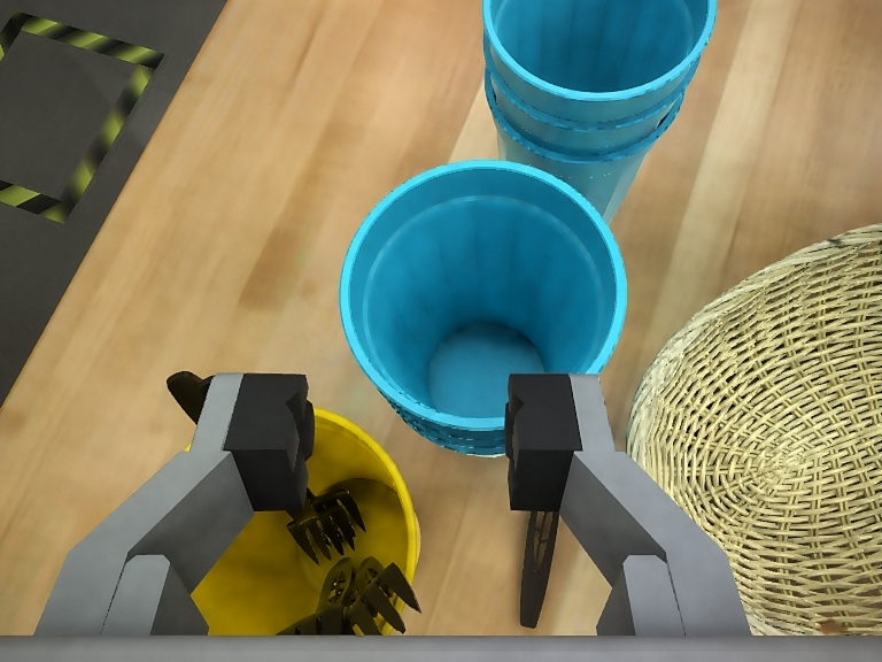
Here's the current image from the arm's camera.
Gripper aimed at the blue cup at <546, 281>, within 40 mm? No
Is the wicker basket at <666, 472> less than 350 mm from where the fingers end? Yes
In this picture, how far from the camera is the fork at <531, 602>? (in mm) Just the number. 310
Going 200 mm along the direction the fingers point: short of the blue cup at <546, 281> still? No
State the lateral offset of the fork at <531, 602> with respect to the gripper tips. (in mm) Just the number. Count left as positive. -47
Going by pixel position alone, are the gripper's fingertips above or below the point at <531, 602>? Above
